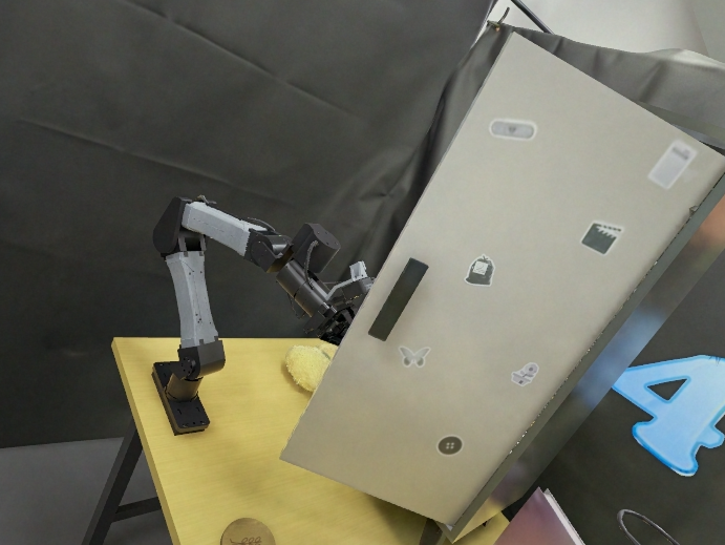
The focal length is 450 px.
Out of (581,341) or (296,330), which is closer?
(581,341)

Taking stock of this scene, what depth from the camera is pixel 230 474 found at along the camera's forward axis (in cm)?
89.4

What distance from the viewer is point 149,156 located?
1.29 m

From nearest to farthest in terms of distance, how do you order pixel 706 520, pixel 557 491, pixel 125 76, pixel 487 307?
1. pixel 487 307
2. pixel 706 520
3. pixel 125 76
4. pixel 557 491

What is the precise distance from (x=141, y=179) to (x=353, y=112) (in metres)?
0.74

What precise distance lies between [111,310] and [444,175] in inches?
49.19

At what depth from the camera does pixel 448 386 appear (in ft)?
2.46

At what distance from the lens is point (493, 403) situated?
76.3cm

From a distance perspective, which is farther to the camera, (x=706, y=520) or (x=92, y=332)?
(x=92, y=332)

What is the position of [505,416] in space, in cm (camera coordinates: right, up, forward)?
(24.6, -24.7, 77.1)

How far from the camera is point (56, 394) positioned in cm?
147.6

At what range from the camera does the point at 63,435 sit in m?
1.57

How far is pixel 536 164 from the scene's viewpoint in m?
0.62

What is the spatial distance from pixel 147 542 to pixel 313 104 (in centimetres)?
151.9

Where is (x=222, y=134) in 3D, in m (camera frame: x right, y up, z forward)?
(-0.438, 0.432, 1.395)

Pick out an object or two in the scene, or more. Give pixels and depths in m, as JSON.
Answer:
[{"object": "brown coaster", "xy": [237, 542], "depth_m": 0.772}, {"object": "cabinet", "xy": [540, 194], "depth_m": 0.636}]

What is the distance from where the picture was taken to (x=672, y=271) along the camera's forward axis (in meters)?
0.68

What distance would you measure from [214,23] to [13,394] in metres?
1.28
